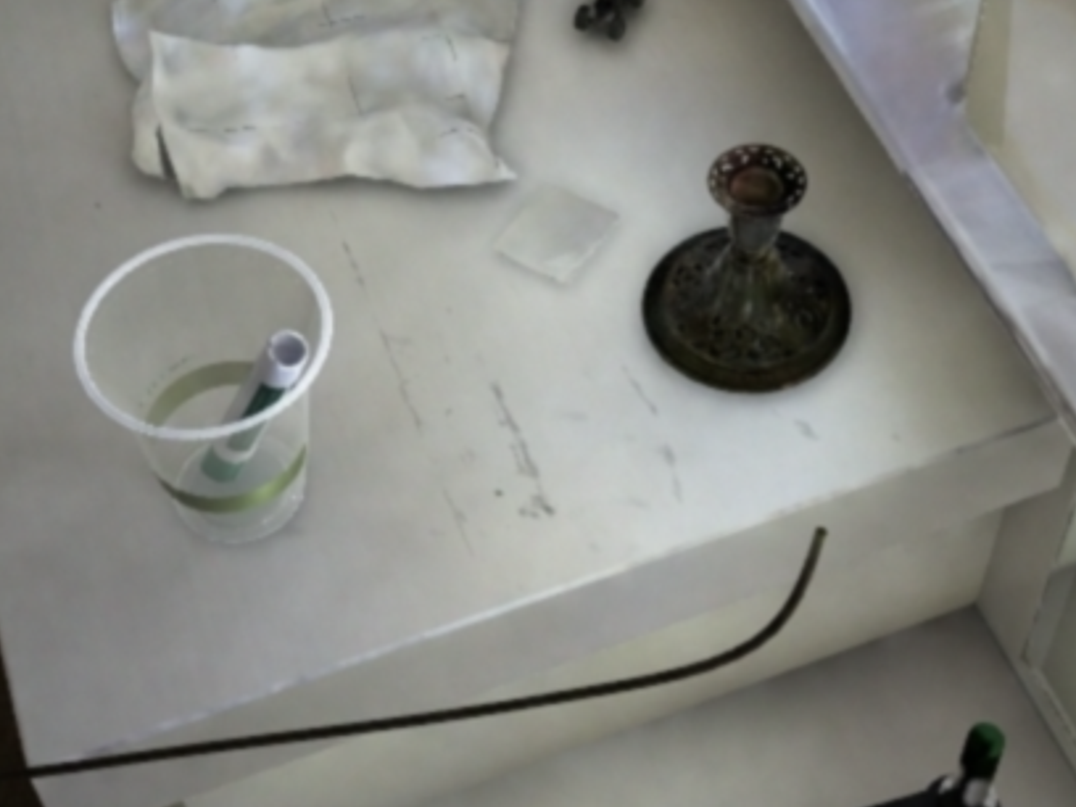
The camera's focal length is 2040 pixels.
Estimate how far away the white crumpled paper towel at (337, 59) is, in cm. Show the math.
Real span ≈ 18.5 cm
Opposite edges: (139, 88), (511, 35)
Apparent span = √((511 − 139)² + (88 − 35)²) = 376 px
Depth = focal length × real span / apparent span = 2040 × 18.5 / 376 = 100.4 cm
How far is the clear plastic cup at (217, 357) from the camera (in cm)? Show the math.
Real span ≈ 11.0 cm
Opposite edges: (139, 254), (305, 471)
Apparent span = √((305 − 139)² + (471 − 254)²) = 273 px
Depth = focal length × real span / apparent span = 2040 × 11.0 / 273 = 82.2 cm
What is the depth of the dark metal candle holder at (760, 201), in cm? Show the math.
Real span ≈ 8.7 cm
Opposite edges: (688, 237), (848, 327)
Apparent span = √((848 − 688)² + (327 − 237)²) = 184 px
Depth = focal length × real span / apparent span = 2040 × 8.7 / 184 = 96.5 cm
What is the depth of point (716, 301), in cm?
89.8
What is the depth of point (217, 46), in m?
0.95
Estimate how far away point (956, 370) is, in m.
0.90
